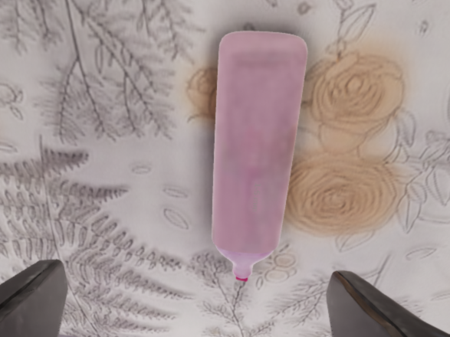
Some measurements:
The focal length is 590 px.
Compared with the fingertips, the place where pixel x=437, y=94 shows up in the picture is higher.
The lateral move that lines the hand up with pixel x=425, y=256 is 3 in right.
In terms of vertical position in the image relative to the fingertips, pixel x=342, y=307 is further down.
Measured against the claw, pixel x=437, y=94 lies right.
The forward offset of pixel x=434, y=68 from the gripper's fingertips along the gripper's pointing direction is 2 in.
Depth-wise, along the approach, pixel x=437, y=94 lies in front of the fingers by 2 in.
